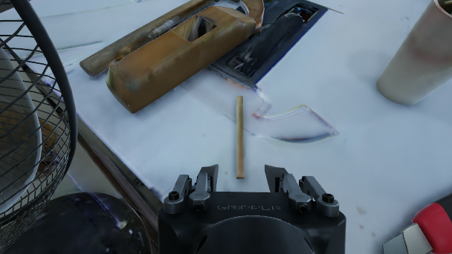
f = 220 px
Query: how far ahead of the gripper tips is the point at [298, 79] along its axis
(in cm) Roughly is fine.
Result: 10
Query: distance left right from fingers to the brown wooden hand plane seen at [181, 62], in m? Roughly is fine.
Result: left by 0.08
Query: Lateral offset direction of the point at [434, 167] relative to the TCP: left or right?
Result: right
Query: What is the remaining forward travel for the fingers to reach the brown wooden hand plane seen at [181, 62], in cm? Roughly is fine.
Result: 7
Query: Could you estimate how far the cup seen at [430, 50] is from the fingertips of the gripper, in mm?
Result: 228
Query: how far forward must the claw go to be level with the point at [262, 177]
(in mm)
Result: 15
